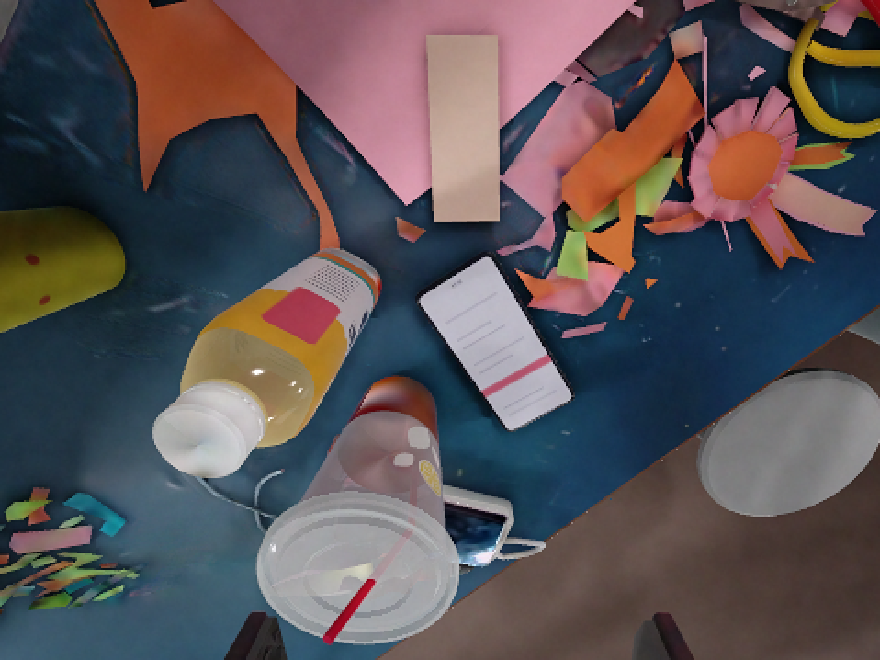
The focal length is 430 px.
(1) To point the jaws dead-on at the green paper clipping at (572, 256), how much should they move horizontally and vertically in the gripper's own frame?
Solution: Move 3.3 inches right and 1.9 inches up.
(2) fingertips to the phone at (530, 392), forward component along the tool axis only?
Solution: Approx. 10.8 inches.
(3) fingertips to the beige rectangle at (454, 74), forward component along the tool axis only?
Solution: Approx. 10.5 inches.
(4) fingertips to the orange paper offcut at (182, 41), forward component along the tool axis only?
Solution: Approx. 10.6 inches.
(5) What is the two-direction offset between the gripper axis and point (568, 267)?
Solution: The gripper should go 3.2 inches right and 1.5 inches up.
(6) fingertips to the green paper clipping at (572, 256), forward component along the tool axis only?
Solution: Approx. 10.9 inches.
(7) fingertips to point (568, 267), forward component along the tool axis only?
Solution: Approx. 10.9 inches.
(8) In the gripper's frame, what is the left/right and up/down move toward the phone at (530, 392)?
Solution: You'd move 2.2 inches right and 2.8 inches down.
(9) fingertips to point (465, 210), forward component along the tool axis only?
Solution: Approx. 10.6 inches.
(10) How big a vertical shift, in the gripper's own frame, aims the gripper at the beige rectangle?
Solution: I'd say 6.5 inches up.
